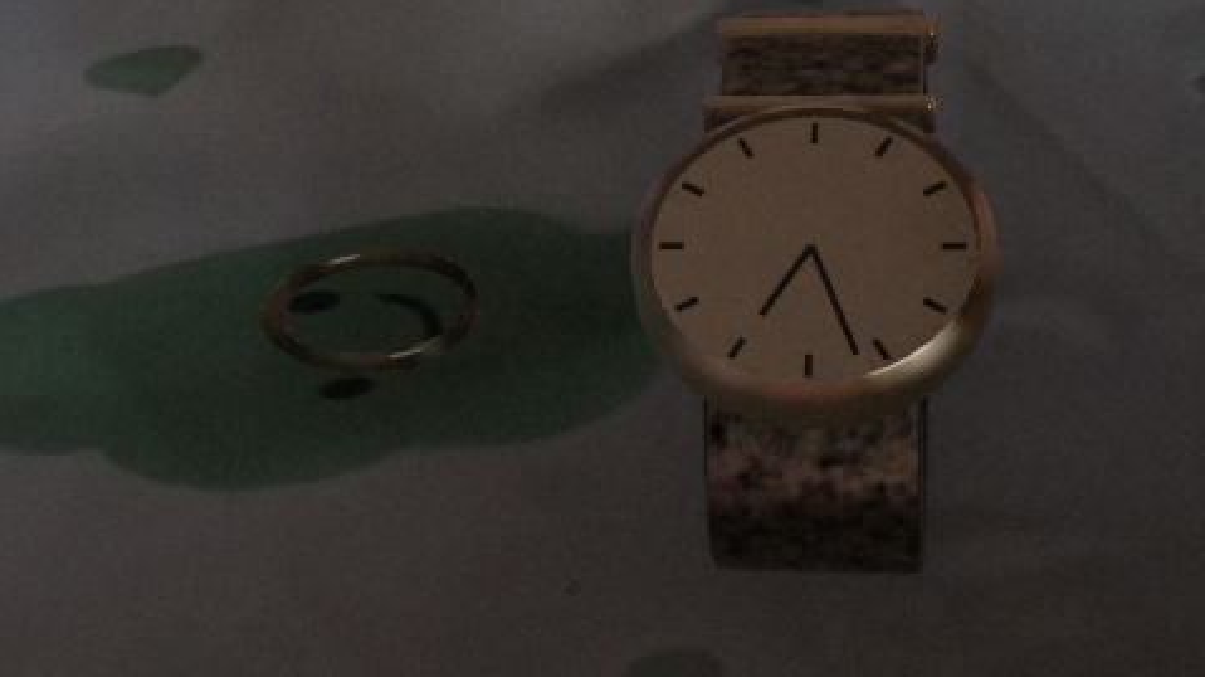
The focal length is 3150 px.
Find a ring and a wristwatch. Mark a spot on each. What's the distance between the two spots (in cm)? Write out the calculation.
Ring: at (323, 358), depth ≈ 28.8 cm
Wristwatch: at (811, 371), depth ≈ 22.9 cm
Difference across the image ≈ 3.4 cm
Depth difference = 28.8 − 22.9 = 5.9 cm
Distance = √(difference across the image² + depth difference²) = √(3.4² + 5.9²) = 6.8 cm
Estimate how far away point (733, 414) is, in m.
0.235
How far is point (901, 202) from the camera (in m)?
0.236
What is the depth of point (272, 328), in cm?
29.3
